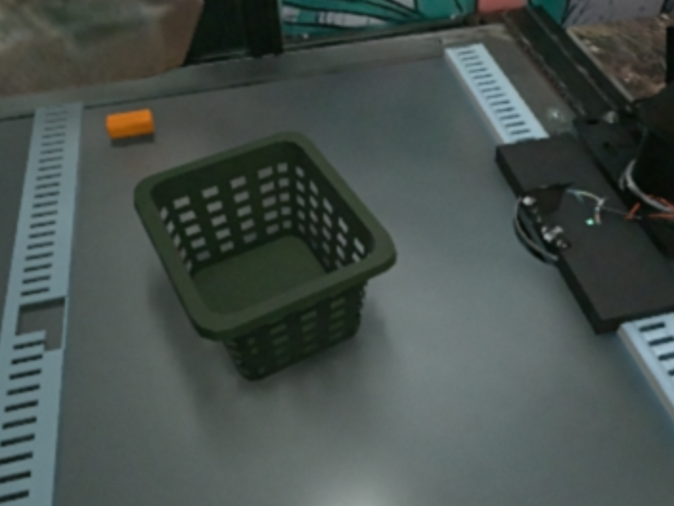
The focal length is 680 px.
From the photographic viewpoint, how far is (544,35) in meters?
0.667

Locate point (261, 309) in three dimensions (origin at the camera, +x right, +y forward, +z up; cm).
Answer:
(-3.7, 34.1, -2.8)

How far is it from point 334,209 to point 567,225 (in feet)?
0.562

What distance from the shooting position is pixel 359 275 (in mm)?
354

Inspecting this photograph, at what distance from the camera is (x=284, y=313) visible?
1.129 feet

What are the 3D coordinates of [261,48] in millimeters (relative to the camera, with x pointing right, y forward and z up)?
(-71, 648, 193)

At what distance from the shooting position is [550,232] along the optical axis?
0.453 metres

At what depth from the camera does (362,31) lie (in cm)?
68.7

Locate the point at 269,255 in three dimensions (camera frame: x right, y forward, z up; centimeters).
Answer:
(-4.6, 47.0, -0.2)

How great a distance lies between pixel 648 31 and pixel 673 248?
329mm

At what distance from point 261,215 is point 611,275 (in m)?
0.234

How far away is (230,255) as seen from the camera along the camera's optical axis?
47.0cm

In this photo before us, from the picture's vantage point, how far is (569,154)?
52.0 centimetres

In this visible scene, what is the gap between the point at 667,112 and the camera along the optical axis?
0.402m

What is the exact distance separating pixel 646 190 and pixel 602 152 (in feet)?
0.206

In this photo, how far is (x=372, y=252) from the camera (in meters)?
0.378

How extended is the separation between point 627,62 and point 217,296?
446 mm
